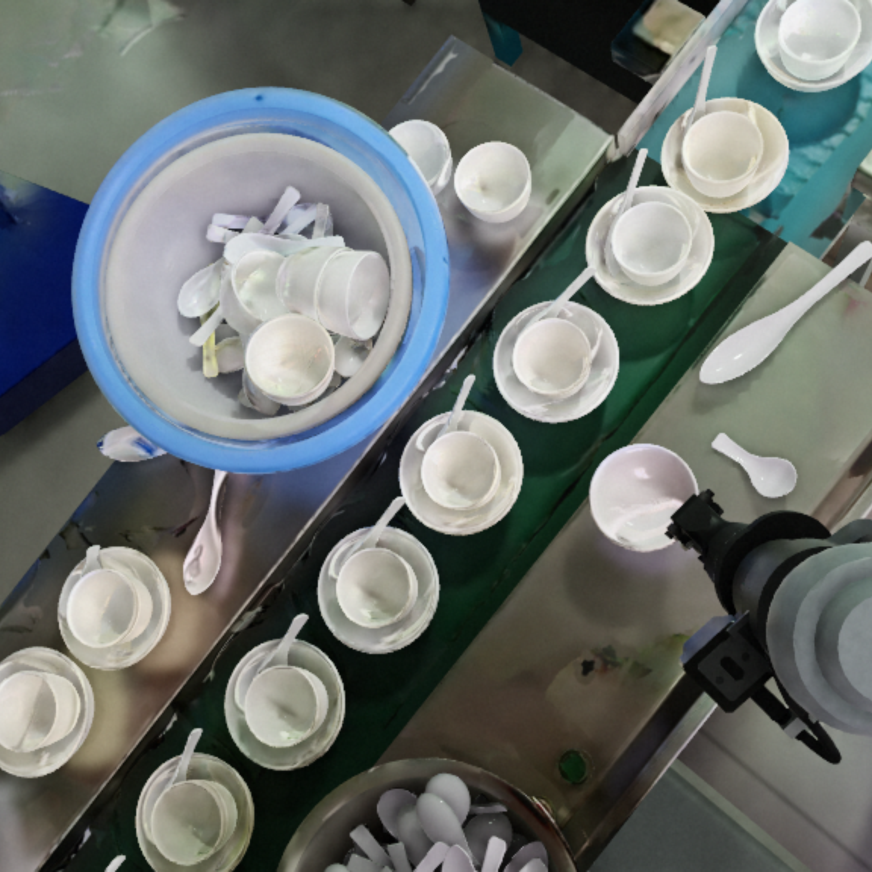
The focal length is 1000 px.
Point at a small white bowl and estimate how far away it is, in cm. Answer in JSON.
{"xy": [630, 498], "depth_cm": 84.5}
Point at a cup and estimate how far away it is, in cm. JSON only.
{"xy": [715, 170], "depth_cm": 94.9}
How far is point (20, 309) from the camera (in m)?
1.847
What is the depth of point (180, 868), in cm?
91.3
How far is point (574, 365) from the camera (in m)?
0.941
